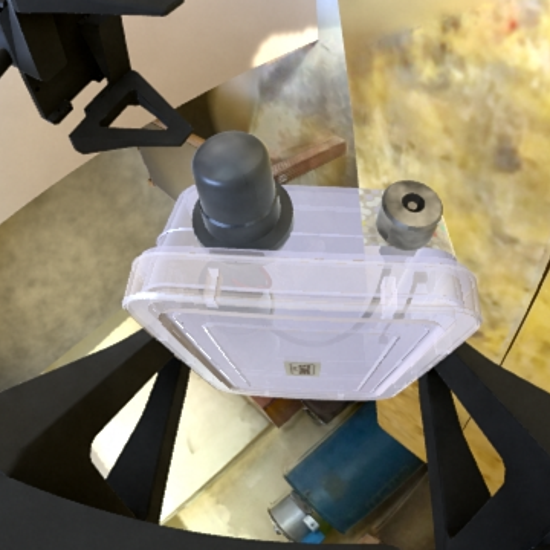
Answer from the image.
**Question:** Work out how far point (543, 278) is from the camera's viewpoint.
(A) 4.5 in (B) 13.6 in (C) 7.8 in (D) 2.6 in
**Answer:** C

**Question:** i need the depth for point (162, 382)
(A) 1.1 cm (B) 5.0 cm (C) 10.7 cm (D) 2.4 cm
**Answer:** C

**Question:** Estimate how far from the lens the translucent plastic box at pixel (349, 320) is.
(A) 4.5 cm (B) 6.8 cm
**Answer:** B

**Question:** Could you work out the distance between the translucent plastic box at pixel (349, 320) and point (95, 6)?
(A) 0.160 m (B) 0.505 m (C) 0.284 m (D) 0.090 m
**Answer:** A

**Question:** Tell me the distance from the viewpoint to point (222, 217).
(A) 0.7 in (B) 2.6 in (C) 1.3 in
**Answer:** B

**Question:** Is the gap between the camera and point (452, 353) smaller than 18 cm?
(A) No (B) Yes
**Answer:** B

